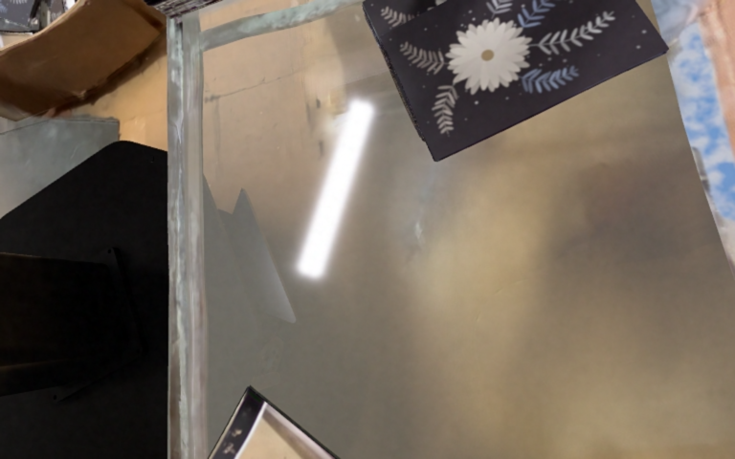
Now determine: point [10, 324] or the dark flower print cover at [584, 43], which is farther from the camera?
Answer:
point [10, 324]
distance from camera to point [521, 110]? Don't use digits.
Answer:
three hundred fourteen millimetres
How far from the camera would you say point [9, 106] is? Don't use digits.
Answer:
one thousand one hundred millimetres
